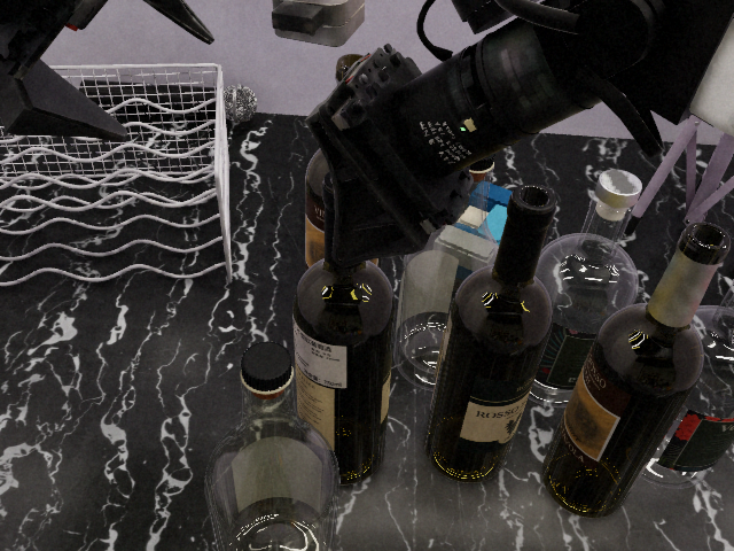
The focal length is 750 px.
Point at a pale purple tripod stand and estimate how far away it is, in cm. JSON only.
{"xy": [699, 196], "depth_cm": 87.7}
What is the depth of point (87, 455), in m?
0.654
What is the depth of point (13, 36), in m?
0.436
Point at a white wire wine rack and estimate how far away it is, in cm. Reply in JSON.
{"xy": [225, 238], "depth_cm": 76.0}
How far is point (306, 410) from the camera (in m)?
0.590
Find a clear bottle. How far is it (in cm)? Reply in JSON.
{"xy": [251, 474], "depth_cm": 46.1}
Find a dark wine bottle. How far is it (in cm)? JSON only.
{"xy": [611, 405], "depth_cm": 53.5}
